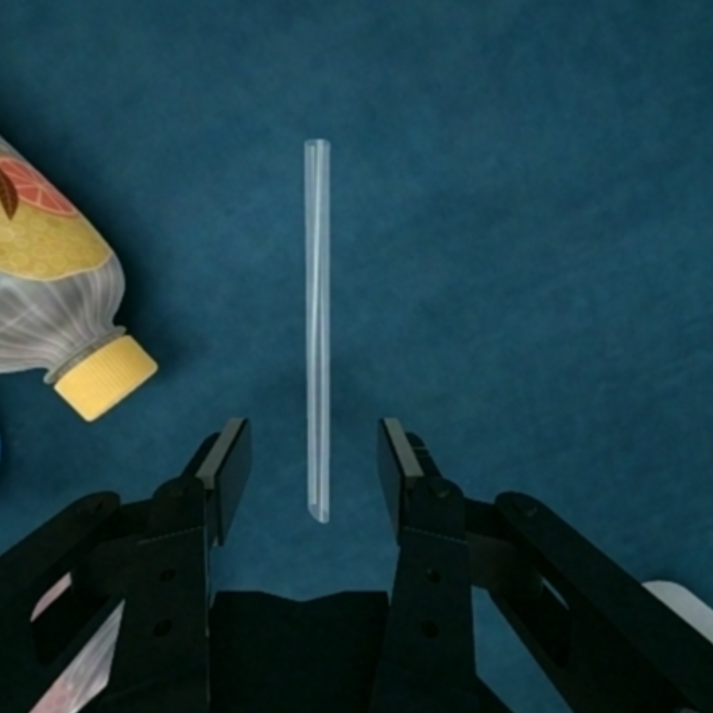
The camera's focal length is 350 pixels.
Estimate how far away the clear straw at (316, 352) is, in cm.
16.5
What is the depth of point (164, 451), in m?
0.181
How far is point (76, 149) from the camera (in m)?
0.155
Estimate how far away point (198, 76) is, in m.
0.150
